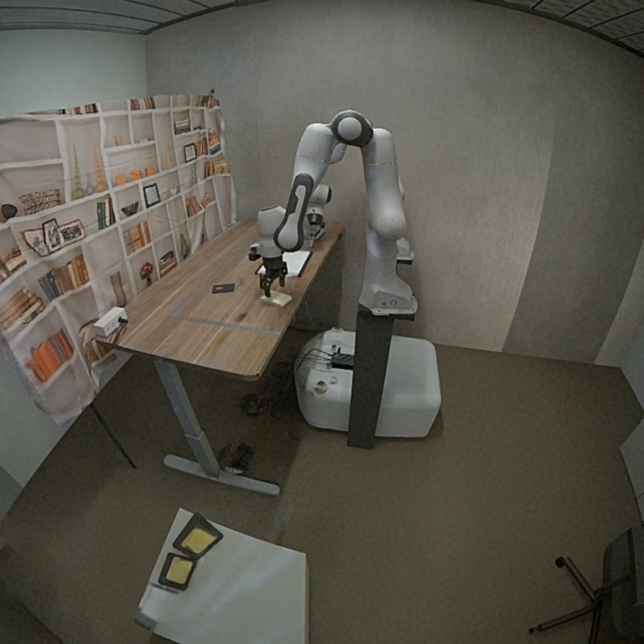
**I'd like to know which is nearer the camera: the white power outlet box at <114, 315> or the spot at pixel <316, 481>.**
Of the white power outlet box at <114, 315> and the spot at pixel <316, 481>, the one in front from the camera's view is the white power outlet box at <114, 315>.

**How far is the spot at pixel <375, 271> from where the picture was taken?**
From the lens, the spot at pixel <375, 271> is about 3.7 ft away.

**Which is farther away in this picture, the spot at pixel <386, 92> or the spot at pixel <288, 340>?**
Ranking the spot at pixel <386, 92> and the spot at pixel <288, 340> by depth, the farther comes out as the spot at pixel <288, 340>.

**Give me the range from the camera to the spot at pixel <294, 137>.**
Looking through the camera, the spot at pixel <294, 137> is about 6.2 ft away.

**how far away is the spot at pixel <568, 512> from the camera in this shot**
The camera sees the spot at pixel <568, 512> at a depth of 4.0 ft.

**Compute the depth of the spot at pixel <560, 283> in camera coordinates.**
The spot at pixel <560, 283> appears at a camera distance of 6.3 ft.

